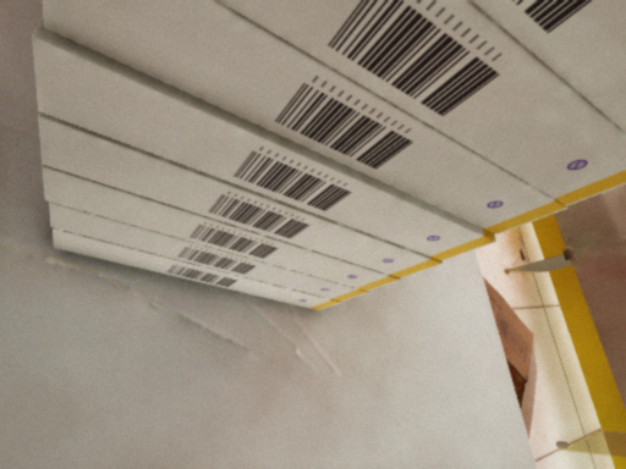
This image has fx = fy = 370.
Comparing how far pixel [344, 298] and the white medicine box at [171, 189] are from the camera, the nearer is the white medicine box at [171, 189].
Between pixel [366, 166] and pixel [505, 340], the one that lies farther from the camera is pixel [505, 340].
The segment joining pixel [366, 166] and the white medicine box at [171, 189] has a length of 54 millimeters.
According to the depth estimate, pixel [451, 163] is 91 millimeters from the camera.
